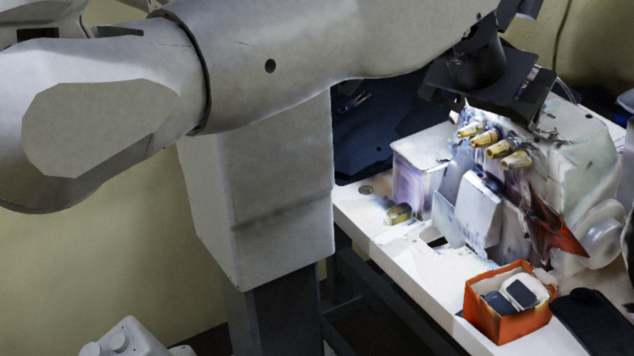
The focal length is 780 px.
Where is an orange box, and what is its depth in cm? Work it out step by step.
Position in the image: (543, 314)
Opposite edges: (465, 319), (557, 282)
Span in the image = sqrt((557 - 465)^2 + (319 - 282)^2) = 99 px
Actual span: about 11.9 cm
Distance = focal length * actual span / span in the image = 780 * 11.9 / 99 = 93.8 cm
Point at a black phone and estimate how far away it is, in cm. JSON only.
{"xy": [612, 349], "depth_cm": 88.3}
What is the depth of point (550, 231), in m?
0.944
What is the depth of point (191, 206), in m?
1.159
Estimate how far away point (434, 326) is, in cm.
197.8
